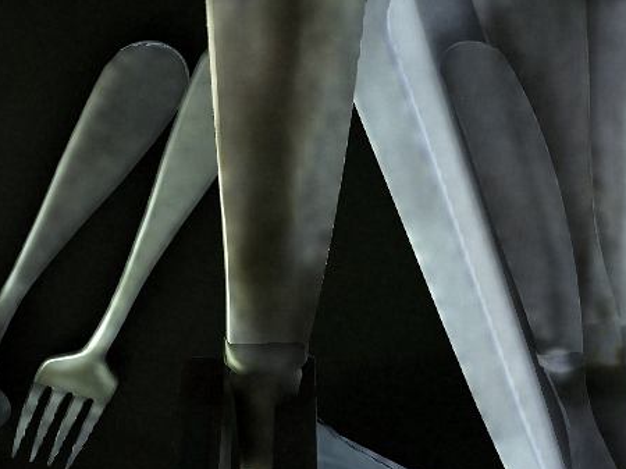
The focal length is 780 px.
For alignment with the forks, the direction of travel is left.
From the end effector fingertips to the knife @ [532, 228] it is 89 mm.
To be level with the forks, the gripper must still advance 65 mm.
